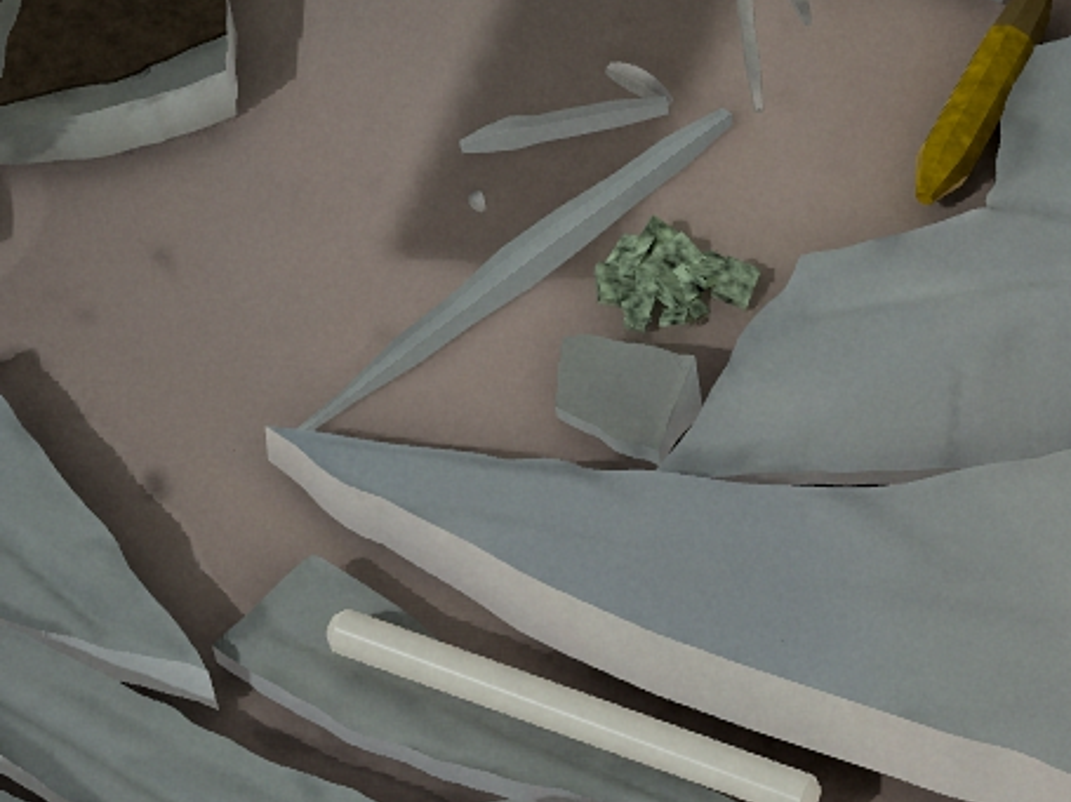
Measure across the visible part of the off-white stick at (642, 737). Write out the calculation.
Physical span ≈ 8.0 cm
Edges: (329, 625), (818, 801)
Apparent span = sqrt((818 - 329)^2 + (801 - 625)^2) = 520 px
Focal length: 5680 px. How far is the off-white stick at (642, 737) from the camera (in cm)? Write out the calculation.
Distance from the camera = focal length * physical span / apparent span = 5680 * 8.0 / 520 = 87.4 cm
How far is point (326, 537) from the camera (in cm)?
89.1
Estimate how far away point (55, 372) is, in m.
0.913
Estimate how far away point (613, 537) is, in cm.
87.2
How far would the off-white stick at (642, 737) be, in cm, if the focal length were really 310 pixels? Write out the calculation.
Distance from the camera = focal length * physical span / apparent span = 310 * 8.0 / 520 = 4.8 cm
